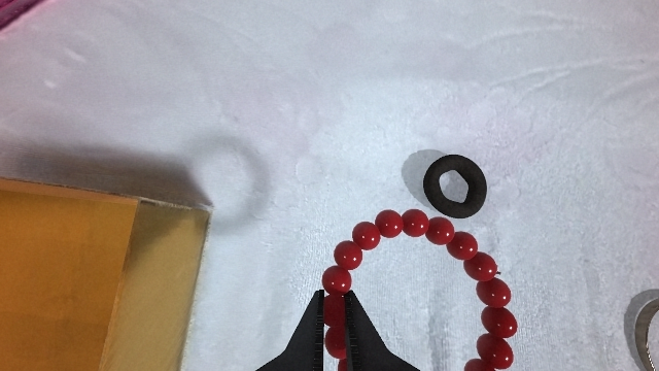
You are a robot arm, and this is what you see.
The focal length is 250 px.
Operator: Next target the bronze bangle: what gripper-frame move gets the fingertips there? [m] Round it.
Robot: 0.20 m right, 0.08 m down, 0.05 m forward
Operator: Looking through the wrist camera, do I go up or down to face the dark hair tie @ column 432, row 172 head-on?
Robot: Up
Operator: left/right distance from the fingertips to the dark hair tie
[m] Round it.
Robot: 0.07 m right
Operator: In the direction the gripper is pointing, how far off is the dark hair tie? [m] Round it.
Robot: 0.10 m
